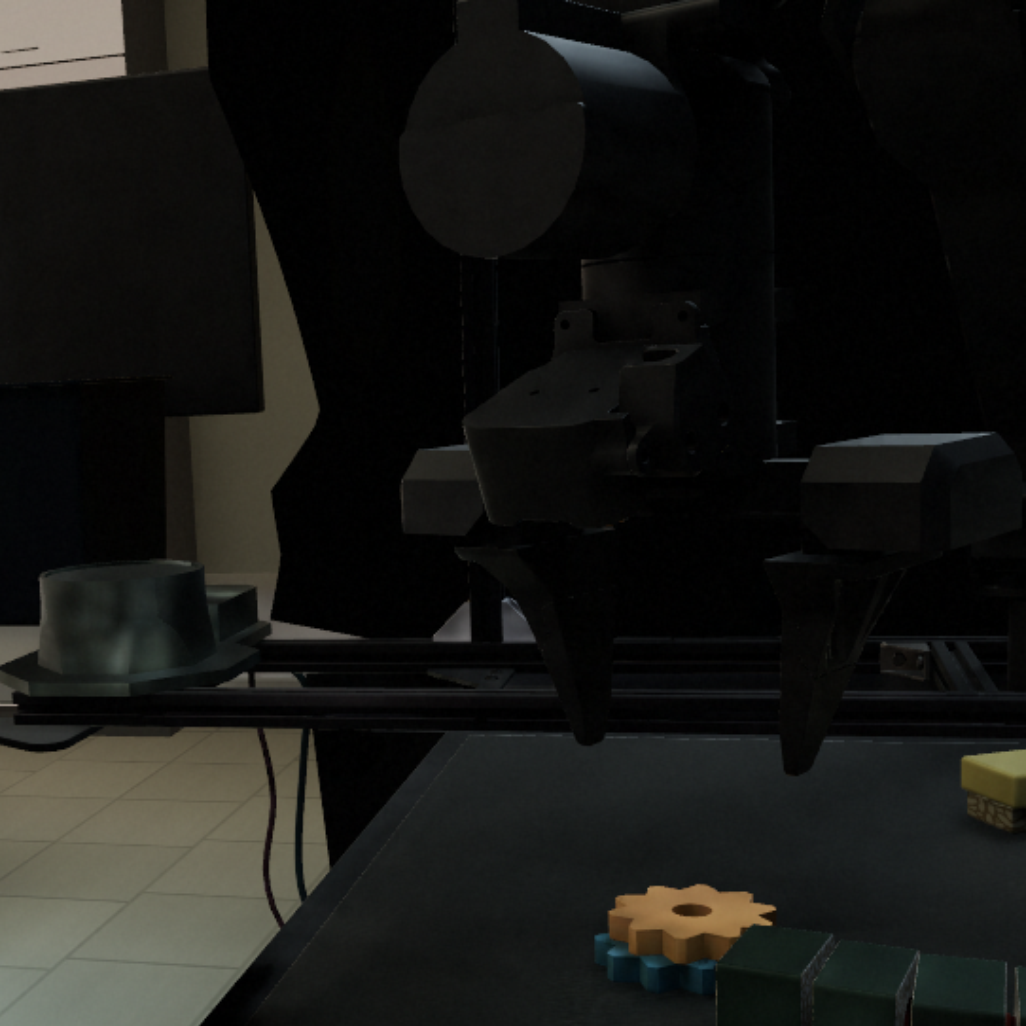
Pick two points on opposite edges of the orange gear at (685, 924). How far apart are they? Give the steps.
True size ≈ 5.3 cm
Edges: (609, 928), (776, 921)
Size in pixels = √((776 - 609)² + (928 - 921)²) = 167 px
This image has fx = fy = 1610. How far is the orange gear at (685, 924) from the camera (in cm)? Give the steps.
Distance = focal length × true size / size in pixels = 1610 × 5.3 / 167 = 51.1 cm
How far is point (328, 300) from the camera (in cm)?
114.1
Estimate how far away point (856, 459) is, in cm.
43.7
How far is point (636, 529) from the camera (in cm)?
103.3
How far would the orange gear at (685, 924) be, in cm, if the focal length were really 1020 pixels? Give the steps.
Distance = focal length × true size / size in pixels = 1020 × 5.3 / 167 = 32.4 cm
